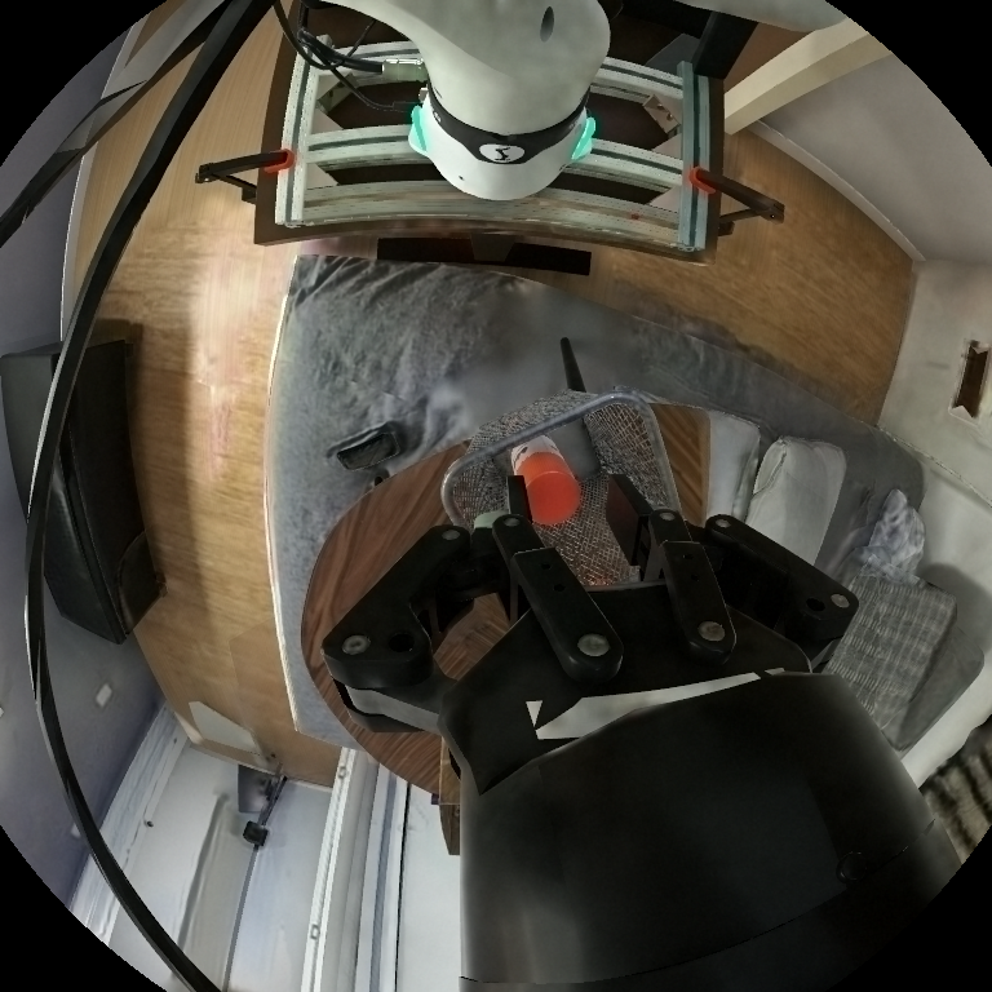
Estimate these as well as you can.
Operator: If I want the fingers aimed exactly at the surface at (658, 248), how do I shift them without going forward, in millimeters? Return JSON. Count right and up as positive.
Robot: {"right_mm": 184, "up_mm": 171}
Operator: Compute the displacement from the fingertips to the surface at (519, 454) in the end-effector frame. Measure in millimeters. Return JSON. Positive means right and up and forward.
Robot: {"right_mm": -16, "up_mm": 3, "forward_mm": 43}
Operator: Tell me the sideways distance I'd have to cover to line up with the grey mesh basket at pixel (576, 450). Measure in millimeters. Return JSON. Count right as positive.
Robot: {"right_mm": 29}
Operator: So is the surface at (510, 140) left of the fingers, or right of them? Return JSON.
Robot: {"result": "left"}
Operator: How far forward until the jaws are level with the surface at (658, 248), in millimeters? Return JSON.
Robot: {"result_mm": 361}
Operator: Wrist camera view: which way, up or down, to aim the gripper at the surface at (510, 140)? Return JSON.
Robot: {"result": "up"}
